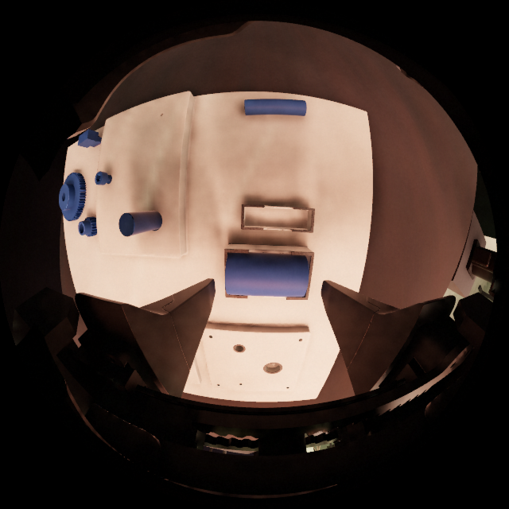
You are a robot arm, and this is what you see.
Q: How far the fingers are from the thin blue cylinder located at (253, 106)? I need it in mm. Just the number.
A: 137
Q: How far to the side of the end effector does the large blue cylinder located at (295, 278) lie? I need it in mm. Just the number. Count right as positive.
A: 18
Q: left or right of the gripper, the point at (223, 162)?
A: left
